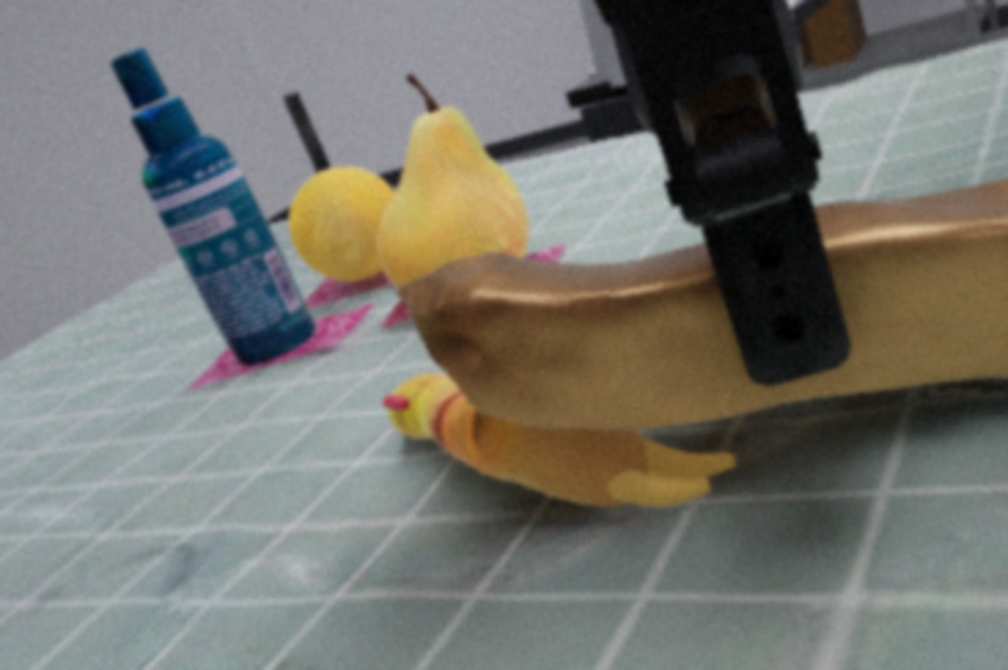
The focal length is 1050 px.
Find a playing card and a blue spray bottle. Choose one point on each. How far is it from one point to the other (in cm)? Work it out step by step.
Playing card: at (333, 333), depth: about 52.3 cm
Blue spray bottle: at (229, 237), depth: about 49.4 cm
Difference across the image: about 6.1 cm
Depth difference = 52.3 - 49.4 = 2.9 cm
Straight-line distance = sqrt(difference across the image^2 + depth difference^2) = sqrt(6.1^2 + 2.9^2) = 6.8 cm
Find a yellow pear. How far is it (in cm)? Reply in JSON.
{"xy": [432, 223], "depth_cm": 46.9}
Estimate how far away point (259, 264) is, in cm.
50.4
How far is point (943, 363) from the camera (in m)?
0.248
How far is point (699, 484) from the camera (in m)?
0.269
